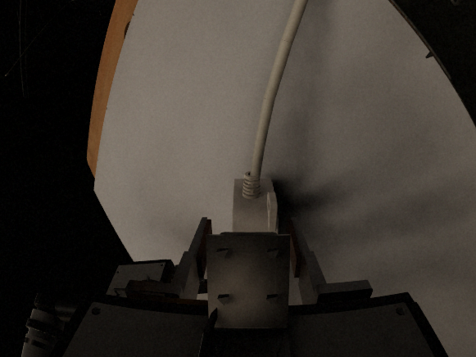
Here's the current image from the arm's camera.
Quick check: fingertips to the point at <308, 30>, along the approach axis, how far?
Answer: 0.4 in
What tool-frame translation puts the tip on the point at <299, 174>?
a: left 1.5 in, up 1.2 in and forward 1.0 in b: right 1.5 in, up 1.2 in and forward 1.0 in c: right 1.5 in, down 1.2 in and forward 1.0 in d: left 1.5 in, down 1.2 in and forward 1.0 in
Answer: b
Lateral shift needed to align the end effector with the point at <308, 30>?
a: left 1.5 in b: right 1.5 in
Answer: b
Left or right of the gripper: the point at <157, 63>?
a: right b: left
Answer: b
